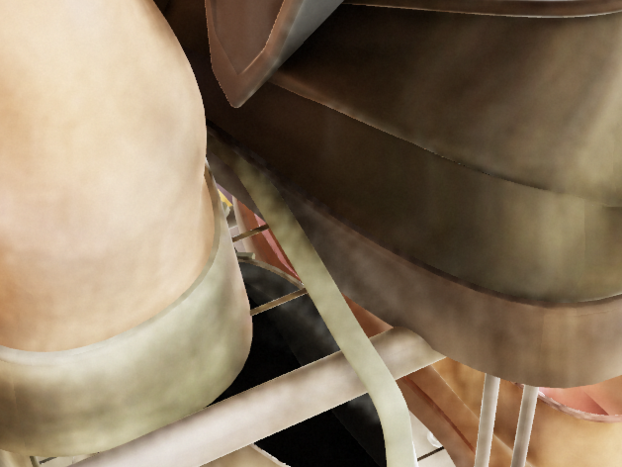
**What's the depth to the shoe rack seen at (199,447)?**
24.3 cm

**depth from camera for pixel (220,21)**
25.3 cm

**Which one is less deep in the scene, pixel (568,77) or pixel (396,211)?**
Pixel (568,77)

